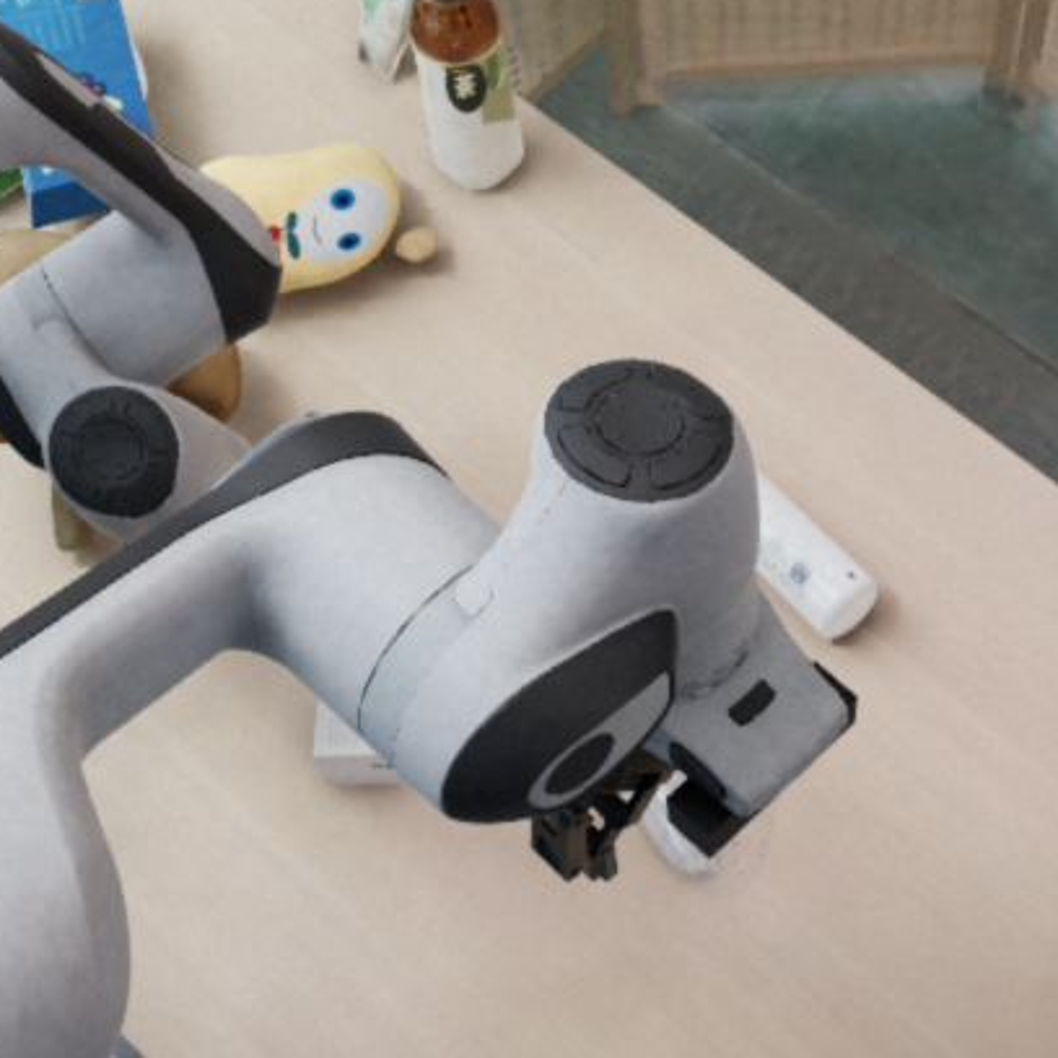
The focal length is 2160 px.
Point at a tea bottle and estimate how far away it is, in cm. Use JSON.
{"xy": [462, 125], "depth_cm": 157.7}
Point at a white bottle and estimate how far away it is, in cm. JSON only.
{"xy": [797, 571], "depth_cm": 142.3}
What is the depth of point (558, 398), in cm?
78.5
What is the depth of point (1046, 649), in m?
1.44
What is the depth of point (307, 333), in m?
1.59
